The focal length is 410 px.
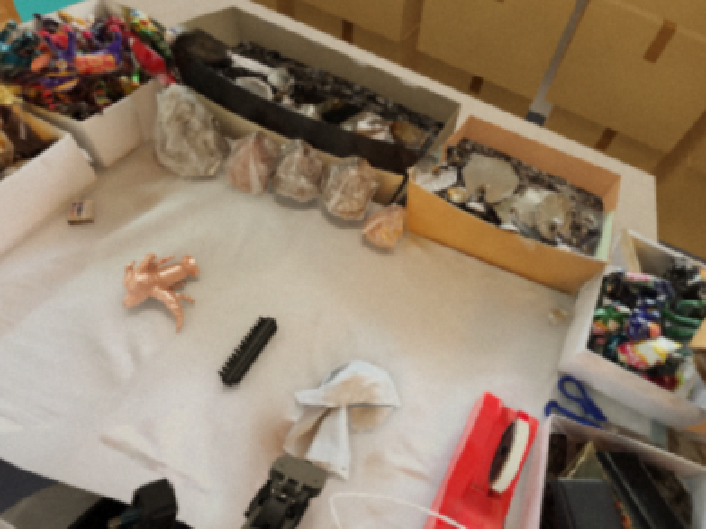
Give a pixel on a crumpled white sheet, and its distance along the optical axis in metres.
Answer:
(317, 434), 0.553 metres

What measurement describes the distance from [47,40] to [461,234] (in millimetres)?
729

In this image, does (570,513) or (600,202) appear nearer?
(570,513)

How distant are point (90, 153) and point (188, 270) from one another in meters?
0.286

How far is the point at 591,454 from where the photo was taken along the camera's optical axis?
0.460 meters

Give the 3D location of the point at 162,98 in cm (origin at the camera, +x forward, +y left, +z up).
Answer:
(82.2, 29.7, 28.9)

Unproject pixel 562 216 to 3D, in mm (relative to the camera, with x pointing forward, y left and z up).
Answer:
(639, -370, 84)

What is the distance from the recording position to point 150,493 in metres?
0.428

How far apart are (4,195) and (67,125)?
0.149 metres

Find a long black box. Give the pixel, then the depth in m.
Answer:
(658, 526), 0.394 m

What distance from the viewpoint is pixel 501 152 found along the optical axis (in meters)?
0.795

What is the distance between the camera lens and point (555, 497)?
0.427 m

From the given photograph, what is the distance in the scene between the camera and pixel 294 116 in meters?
0.761

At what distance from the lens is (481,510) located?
46.5cm

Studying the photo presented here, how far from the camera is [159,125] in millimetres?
824

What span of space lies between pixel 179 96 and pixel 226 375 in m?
0.502

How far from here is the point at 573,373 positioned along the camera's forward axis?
588 mm

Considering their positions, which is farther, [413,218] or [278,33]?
[278,33]

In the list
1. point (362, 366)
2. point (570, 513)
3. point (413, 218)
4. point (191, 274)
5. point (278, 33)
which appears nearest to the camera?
point (570, 513)
